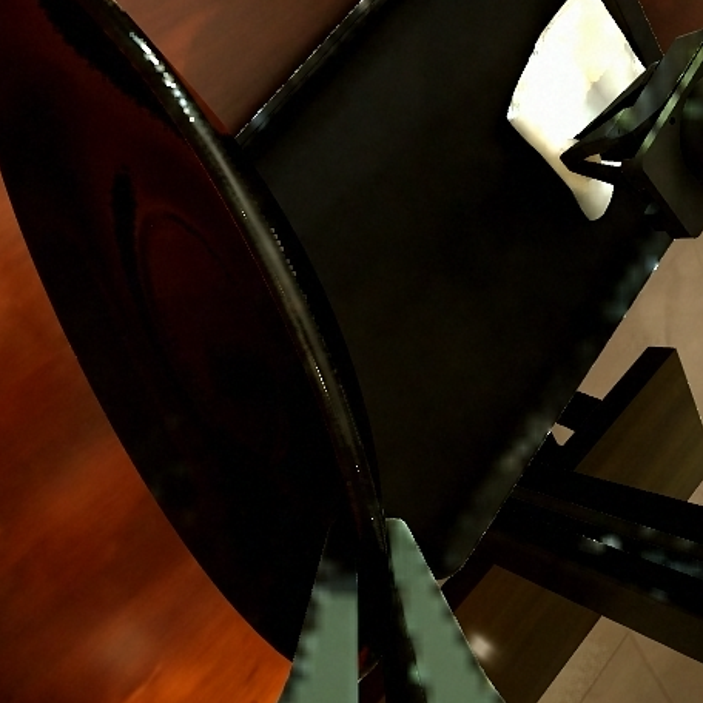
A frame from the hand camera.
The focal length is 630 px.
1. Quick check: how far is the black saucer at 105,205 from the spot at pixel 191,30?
8.6 inches
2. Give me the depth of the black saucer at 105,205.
6.3 inches
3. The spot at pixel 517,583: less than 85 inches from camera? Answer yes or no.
yes
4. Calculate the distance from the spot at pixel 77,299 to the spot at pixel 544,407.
14.8 inches
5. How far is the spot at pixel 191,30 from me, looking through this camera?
13.1 inches
